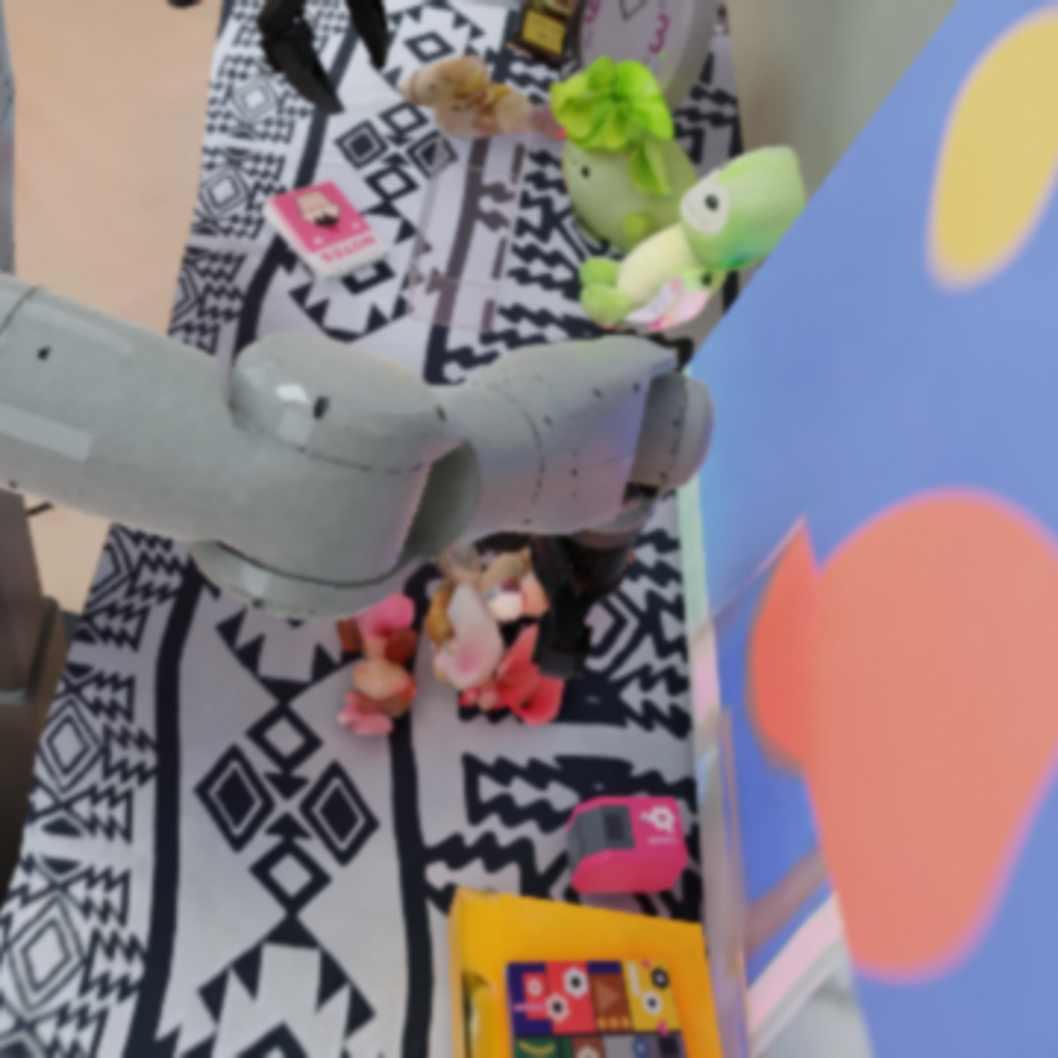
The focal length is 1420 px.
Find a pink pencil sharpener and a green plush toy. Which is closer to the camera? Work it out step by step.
Pink pencil sharpener: at (612, 830), depth ≈ 103.6 cm
Green plush toy: at (683, 277), depth ≈ 135.8 cm
Comparison: 103.6 < 135.8
Answer: pink pencil sharpener
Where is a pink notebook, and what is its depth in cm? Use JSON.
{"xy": [315, 216], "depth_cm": 147.2}
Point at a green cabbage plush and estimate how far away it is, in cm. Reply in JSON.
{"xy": [618, 127], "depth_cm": 138.2}
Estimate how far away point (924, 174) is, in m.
1.036
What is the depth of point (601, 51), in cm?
158.7
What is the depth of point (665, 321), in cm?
138.7
